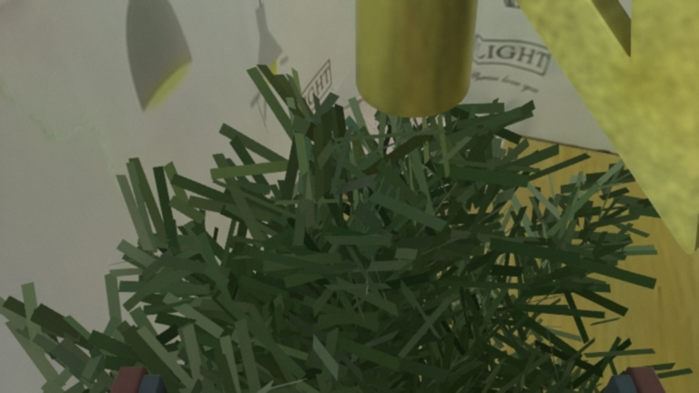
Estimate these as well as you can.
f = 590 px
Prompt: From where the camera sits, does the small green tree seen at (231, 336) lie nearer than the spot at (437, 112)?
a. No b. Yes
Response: a

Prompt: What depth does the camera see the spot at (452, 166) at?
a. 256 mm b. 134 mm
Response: b

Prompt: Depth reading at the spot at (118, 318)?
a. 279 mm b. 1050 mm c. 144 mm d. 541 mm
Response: c

